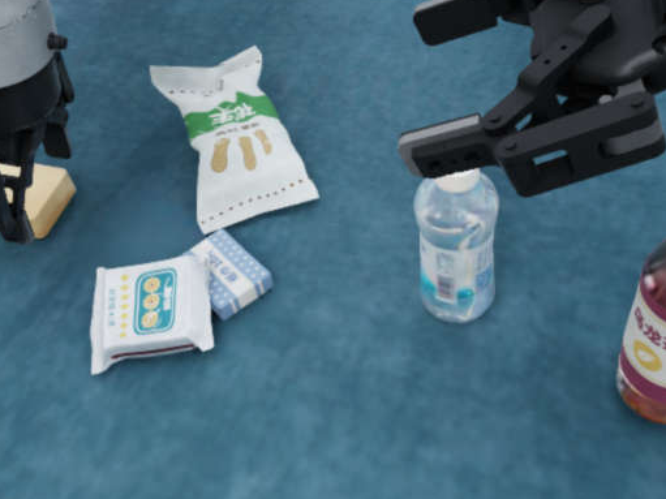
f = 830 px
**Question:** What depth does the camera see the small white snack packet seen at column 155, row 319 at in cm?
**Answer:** 67.0

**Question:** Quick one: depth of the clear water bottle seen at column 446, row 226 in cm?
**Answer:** 57.3

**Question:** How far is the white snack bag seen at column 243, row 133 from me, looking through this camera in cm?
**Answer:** 77.0

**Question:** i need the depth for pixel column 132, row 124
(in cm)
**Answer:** 87.1

